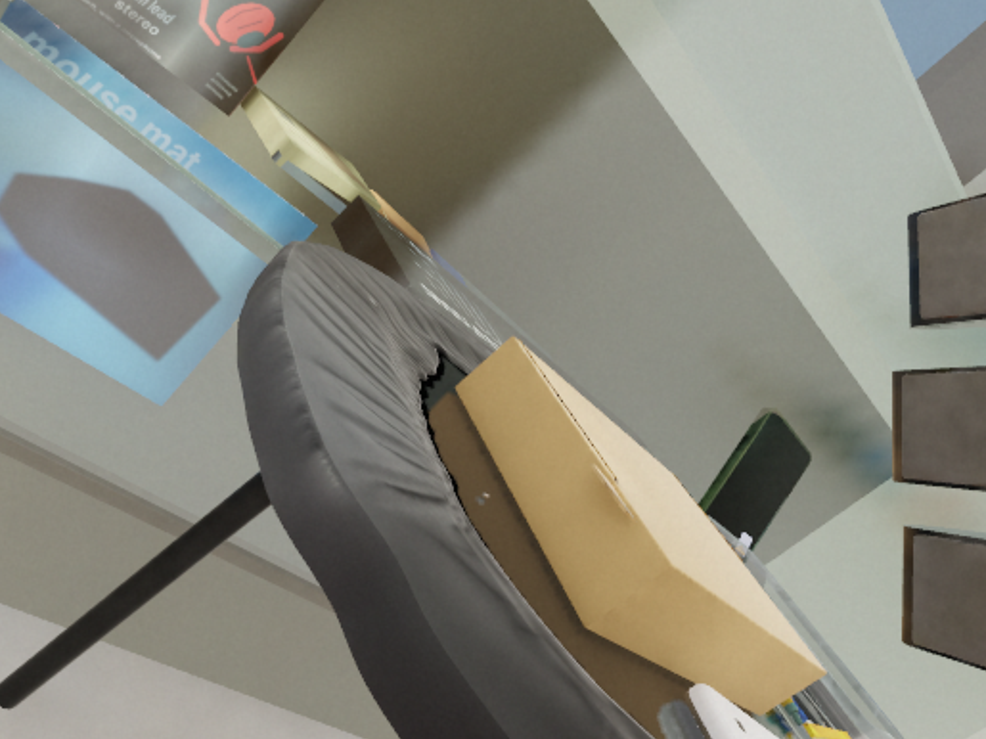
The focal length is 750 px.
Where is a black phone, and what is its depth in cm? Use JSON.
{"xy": [766, 454], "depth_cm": 67.6}
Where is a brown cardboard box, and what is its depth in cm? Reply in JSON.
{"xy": [659, 609], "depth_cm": 31.1}
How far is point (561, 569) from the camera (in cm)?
32.3
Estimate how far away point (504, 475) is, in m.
0.368
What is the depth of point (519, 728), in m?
0.200
